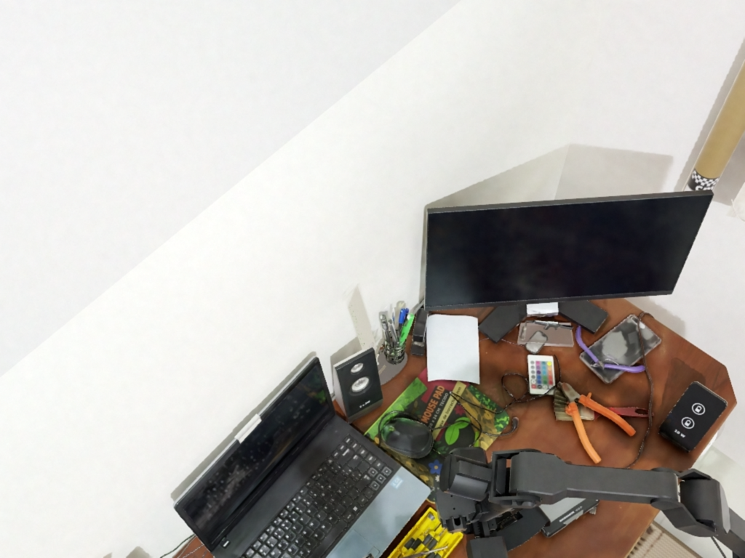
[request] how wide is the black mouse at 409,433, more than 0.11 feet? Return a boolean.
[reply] true
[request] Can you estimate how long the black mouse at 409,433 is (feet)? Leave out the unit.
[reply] 0.3
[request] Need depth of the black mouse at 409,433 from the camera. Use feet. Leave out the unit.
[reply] 5.2
